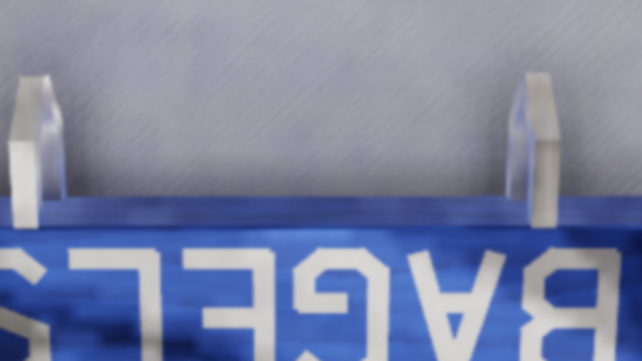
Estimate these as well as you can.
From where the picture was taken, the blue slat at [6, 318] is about 114 mm away.
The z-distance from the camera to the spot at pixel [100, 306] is 114 mm.
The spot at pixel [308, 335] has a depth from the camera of 115 mm.
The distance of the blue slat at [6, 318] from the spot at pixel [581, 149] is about 75 mm.
